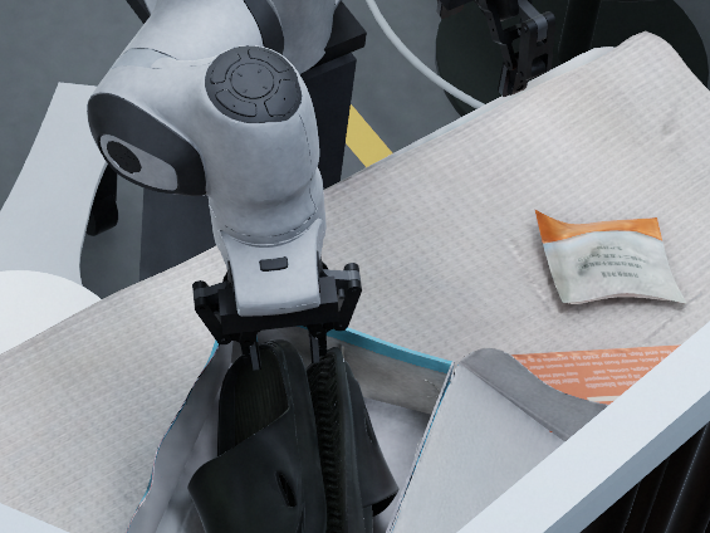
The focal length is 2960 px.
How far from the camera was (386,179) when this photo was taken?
2.698 meters

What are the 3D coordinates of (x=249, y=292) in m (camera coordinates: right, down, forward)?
(-0.080, 0.019, 2.235)

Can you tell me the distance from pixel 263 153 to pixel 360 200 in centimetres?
52.1

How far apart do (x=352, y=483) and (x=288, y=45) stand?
516 millimetres

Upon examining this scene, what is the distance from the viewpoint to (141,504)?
2.339 meters

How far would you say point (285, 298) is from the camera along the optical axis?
87.92 inches

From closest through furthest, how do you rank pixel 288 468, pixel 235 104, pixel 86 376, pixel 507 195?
pixel 235 104
pixel 288 468
pixel 86 376
pixel 507 195

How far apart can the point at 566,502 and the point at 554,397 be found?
123.5 centimetres

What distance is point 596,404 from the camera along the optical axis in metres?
2.449

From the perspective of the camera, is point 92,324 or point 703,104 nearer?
point 92,324

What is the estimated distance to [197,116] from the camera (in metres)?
2.169

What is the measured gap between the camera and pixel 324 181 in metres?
2.914

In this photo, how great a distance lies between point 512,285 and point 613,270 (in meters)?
0.092

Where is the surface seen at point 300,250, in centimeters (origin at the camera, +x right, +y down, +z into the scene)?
(-4.1, -1.2, 224.6)

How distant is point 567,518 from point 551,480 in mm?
17

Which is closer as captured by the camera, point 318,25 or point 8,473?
point 8,473

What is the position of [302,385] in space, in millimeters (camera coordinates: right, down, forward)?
(-44, 98, 2454)

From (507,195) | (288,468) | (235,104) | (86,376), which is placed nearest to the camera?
(235,104)

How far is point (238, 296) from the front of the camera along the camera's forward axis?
223.5 centimetres

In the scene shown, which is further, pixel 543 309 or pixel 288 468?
pixel 543 309

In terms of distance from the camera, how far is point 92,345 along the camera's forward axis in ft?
8.385

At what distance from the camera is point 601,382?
2.522 meters

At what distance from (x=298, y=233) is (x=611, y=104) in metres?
0.614
